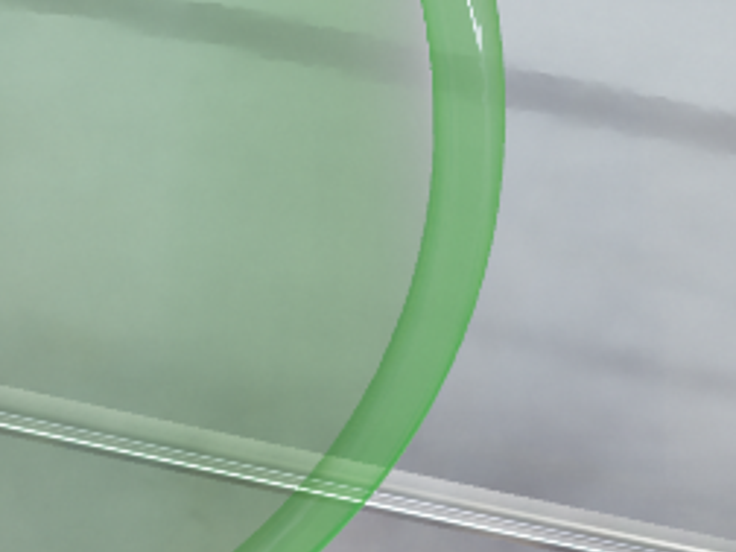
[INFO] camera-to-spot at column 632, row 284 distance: 233 millimetres
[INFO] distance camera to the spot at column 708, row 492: 251 millimetres
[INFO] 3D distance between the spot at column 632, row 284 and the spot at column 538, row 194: 13 millimetres
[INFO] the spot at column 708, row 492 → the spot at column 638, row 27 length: 56 millimetres
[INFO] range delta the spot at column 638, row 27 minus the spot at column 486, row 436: -33 millimetres
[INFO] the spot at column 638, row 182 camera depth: 225 millimetres
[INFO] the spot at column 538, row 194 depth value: 226 millimetres
